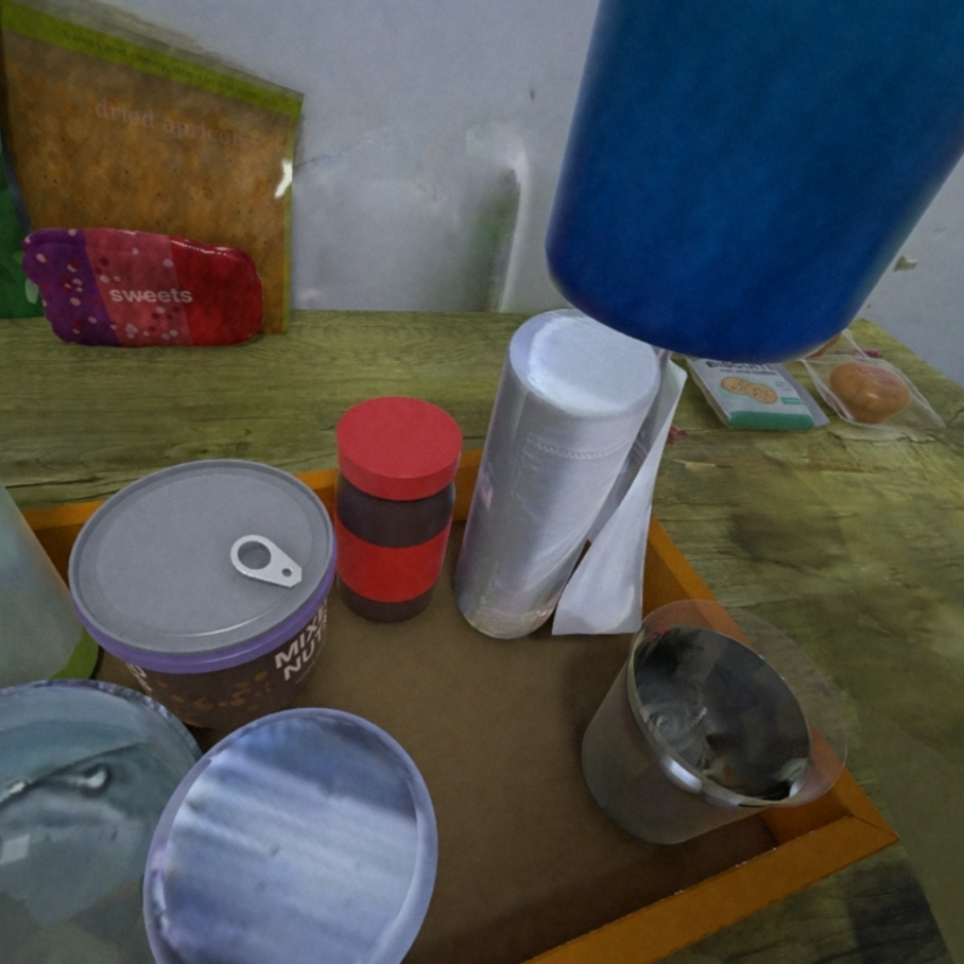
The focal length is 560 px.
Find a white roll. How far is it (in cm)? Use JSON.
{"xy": [566, 442], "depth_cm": 20.6}
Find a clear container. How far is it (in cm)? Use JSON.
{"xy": [745, 703], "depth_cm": 23.6}
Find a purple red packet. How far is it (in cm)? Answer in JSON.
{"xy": [71, 264], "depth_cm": 39.3}
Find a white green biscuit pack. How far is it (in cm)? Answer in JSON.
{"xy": [775, 391], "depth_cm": 47.8}
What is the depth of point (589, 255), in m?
0.167
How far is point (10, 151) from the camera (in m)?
0.398
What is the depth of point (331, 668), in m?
0.284
